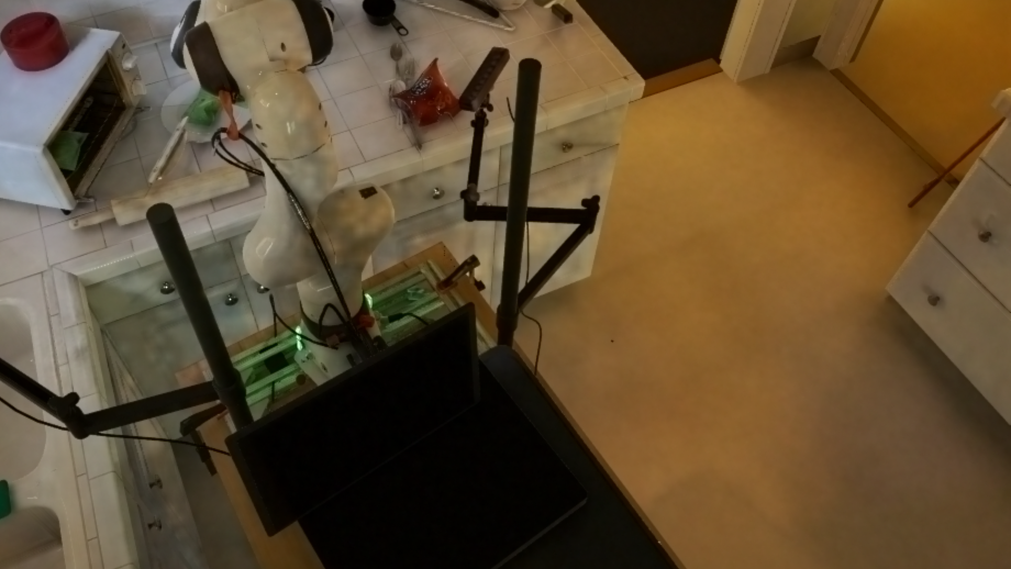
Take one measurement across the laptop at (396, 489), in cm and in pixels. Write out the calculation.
True size ~ 37.1 cm
Opposite edges: (308, 542), (524, 413)
Apparent size = sqrt((524 - 308)**2 + (542 - 413)**2) = 252 px
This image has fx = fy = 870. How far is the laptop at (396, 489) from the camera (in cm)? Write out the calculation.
Depth = focal length * true size / apparent size = 870 * 37.1 / 252 = 128.1 cm
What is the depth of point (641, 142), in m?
3.17
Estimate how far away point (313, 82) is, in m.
2.05
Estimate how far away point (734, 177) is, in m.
3.06
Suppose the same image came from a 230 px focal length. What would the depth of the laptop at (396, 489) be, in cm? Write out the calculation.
Depth = focal length * true size / apparent size = 230 * 37.1 / 252 = 33.9 cm
